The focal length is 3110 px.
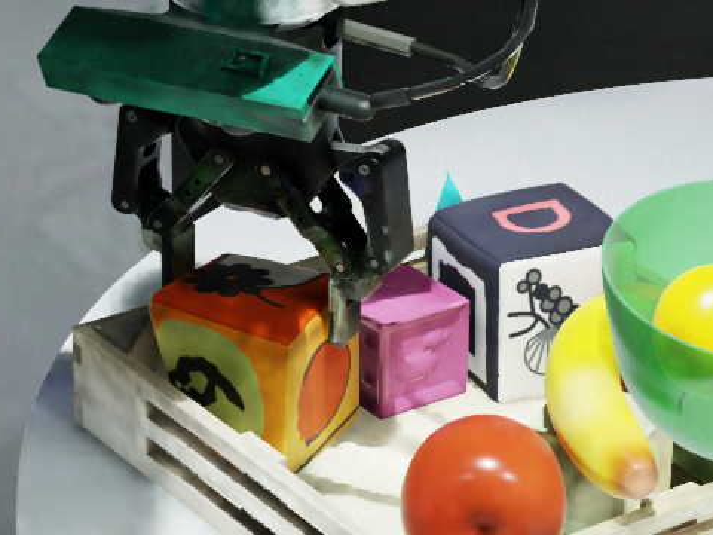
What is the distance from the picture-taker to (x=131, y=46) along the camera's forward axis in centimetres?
137.6

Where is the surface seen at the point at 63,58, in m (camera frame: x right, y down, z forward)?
(-0.130, -0.092, 1.377)

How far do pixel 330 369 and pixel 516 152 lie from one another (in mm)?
393

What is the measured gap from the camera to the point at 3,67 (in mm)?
2401

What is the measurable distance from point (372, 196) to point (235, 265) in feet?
0.386

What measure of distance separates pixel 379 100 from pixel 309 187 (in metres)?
0.134

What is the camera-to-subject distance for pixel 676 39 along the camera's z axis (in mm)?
2415

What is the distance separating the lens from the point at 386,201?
4.714 ft

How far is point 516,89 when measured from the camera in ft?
8.348

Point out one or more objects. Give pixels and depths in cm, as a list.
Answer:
- yellow banana (585, 382): 140.5 cm

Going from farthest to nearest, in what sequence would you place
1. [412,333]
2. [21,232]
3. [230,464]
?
[21,232], [412,333], [230,464]

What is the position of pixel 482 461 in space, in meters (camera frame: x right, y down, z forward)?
(0.056, 0.086, 1.378)

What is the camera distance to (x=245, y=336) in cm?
147.0

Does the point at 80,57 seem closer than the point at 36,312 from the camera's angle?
Yes

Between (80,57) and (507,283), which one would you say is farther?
(507,283)

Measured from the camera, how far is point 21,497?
1491 mm

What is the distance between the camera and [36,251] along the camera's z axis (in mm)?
2496

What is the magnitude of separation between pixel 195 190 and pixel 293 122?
5.96 inches
